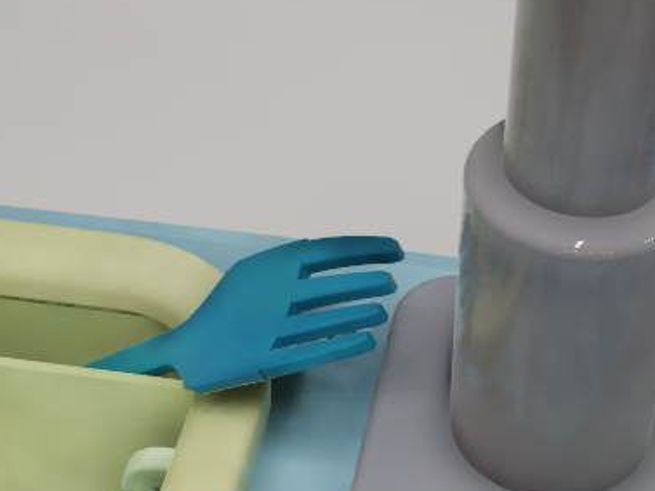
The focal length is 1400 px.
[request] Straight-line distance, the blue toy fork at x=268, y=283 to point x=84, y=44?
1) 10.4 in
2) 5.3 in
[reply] 1
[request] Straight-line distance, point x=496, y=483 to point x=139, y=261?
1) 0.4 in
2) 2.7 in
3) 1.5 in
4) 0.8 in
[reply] 2
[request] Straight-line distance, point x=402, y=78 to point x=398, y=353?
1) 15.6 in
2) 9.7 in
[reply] 2
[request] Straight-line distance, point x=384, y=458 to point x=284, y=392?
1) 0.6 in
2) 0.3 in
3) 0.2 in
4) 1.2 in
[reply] 4
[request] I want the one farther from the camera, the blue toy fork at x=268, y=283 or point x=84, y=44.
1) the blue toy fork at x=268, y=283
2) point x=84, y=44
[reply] 2
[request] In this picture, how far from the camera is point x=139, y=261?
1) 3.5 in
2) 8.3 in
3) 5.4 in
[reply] 2
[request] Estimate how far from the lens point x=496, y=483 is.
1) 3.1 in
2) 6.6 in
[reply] 2
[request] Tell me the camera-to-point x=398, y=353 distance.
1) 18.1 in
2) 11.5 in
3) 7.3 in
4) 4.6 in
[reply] 3
